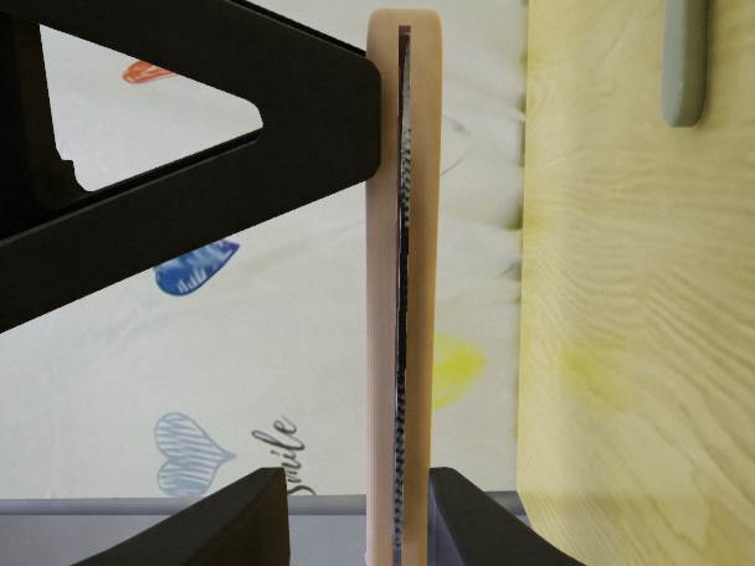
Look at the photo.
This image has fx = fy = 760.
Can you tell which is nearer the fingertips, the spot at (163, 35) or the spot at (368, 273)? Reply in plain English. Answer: If you compare the spot at (163, 35) and the spot at (368, 273), the one nearest the gripper jaws is the spot at (368, 273).
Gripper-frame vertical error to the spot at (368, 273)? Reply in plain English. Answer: The up/down offset of the spot at (368, 273) from the tool axis, in gripper coordinates, is 21 millimeters up.
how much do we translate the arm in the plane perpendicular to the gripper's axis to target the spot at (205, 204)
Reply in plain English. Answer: For a straight-on approach to the spot at (205, 204), shift the end effector 20 millimeters left and 33 millimeters up.
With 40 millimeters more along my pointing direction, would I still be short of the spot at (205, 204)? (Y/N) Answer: N
